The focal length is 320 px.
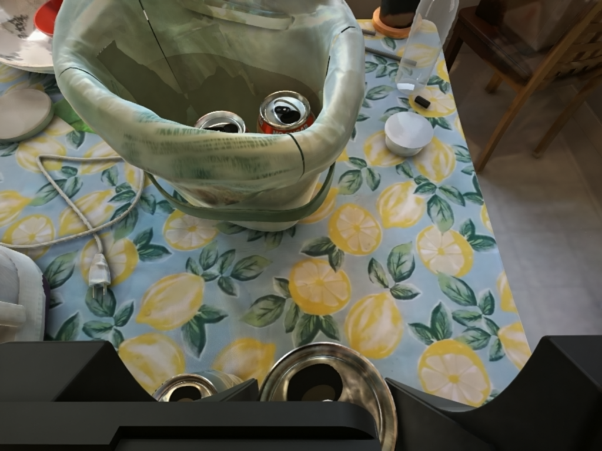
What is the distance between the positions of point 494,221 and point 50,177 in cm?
142.6

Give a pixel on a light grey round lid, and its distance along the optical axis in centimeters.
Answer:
(26, 109), 52.8 centimeters

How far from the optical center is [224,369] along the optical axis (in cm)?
36.5

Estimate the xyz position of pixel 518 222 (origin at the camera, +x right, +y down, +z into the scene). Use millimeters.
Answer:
(890, -13, 1290)

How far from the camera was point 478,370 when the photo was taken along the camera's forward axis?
36.4 cm

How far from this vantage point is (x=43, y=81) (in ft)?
1.90

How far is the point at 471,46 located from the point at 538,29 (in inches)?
9.23

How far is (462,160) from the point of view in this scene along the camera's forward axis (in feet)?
1.64

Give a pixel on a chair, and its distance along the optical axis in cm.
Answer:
[579, 51], 95.6 cm

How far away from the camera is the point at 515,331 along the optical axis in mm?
383

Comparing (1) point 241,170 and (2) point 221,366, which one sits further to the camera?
(2) point 221,366

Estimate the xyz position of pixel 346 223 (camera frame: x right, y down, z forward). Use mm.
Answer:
(65, -3, 450)

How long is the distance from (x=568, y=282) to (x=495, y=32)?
95.6 cm

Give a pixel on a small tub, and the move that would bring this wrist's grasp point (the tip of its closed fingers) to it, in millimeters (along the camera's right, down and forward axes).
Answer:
(416, 129), offset (170, -223, 339)

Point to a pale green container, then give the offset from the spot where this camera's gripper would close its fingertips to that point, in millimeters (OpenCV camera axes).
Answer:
[213, 164], offset (-80, -125, 112)

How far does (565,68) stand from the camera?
3.319 feet

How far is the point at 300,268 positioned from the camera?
1.379 ft

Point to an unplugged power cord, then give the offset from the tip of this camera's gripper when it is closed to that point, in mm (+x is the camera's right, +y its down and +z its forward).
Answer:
(101, 272), offset (-259, -15, 251)

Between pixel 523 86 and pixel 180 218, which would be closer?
pixel 180 218

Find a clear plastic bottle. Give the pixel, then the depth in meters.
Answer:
[425, 53], 0.486 meters

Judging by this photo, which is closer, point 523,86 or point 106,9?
point 106,9

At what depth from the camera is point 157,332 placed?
1.258 ft

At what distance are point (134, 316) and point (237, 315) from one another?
0.421ft
